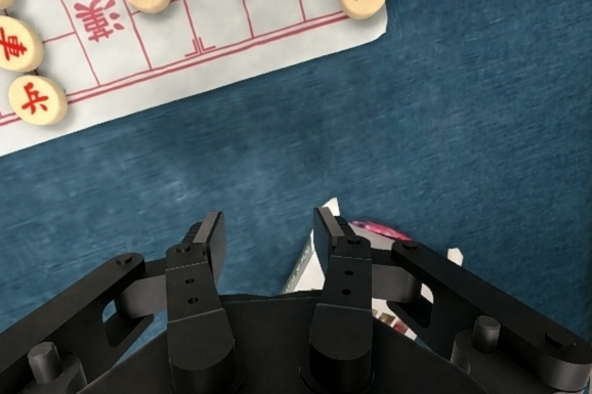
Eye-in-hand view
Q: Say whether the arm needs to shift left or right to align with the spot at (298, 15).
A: right
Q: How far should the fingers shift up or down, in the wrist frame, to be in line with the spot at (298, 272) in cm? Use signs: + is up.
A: -4.7
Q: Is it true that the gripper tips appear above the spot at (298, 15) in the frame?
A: no
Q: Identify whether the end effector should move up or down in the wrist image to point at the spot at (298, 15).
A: up
